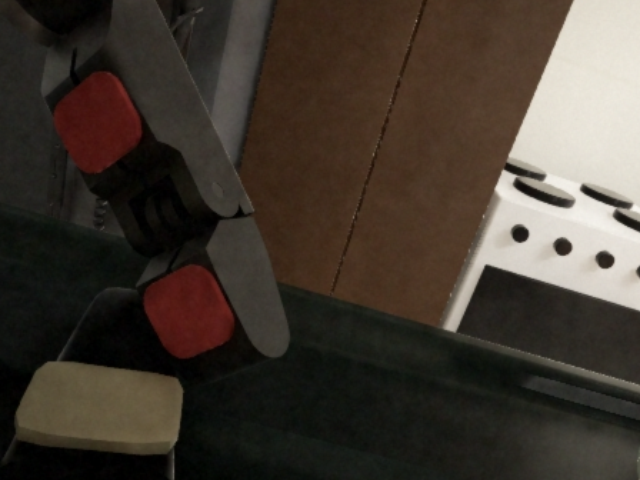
How far back from the spot at pixel (103, 25) is the spot at pixel (552, 257) along the optical axis?
roughly 1.06 metres
How far back from the lens is the spot at pixel (620, 152)?
roughly 1.74 metres
Tell me: the spot at pixel (550, 423) or the spot at pixel (397, 172), which is nearer the camera?
the spot at pixel (550, 423)
Tell me the distance from the camera to the spot at pixel (372, 197).
roughly 1.27 metres
Tell me the distance between the spot at pixel (620, 152) and the spot at pixel (550, 423).
roughly 1.67 metres
Tell me how far into the scene the spot at pixel (257, 172) sits, measured from the camera.
roughly 1.27 metres
So how far is the spot at pixel (552, 257) from the spot at pixel (103, 25)?
roughly 1.22 metres
How far is the spot at pixel (372, 197) away from the spot at pixel (397, 172)?
roughly 0.08 metres
